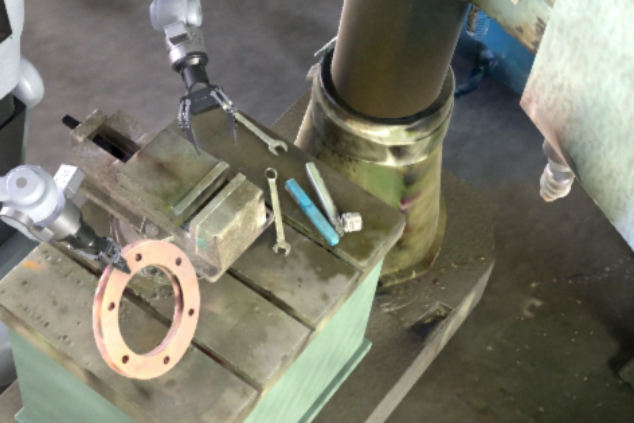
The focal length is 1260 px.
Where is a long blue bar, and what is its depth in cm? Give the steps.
Pixel: (332, 241)
Edge pixels: (307, 205), (336, 243)
Size in pixels = √((336 - 307)² + (243 - 205)²) = 48 px
Physical size ≈ 10.6 cm
Depth = focal length × physical size / size in pixels = 1260 × 10.6 / 48 = 278.2 cm
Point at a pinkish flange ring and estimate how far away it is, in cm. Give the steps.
Pixel: (108, 302)
Edge pixels: (134, 378), (157, 240)
Size in pixels = √((157 - 134)² + (378 - 240)²) = 140 px
Physical size ≈ 26.2 cm
Depth = focal length × physical size / size in pixels = 1260 × 26.2 / 140 = 235.8 cm
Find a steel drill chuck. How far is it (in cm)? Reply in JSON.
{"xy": [554, 184], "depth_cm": 230.4}
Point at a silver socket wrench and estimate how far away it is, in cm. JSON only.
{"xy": [333, 220], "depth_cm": 268.0}
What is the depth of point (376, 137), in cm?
291.0
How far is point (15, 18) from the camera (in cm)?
243.8
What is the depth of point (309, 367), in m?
2.814
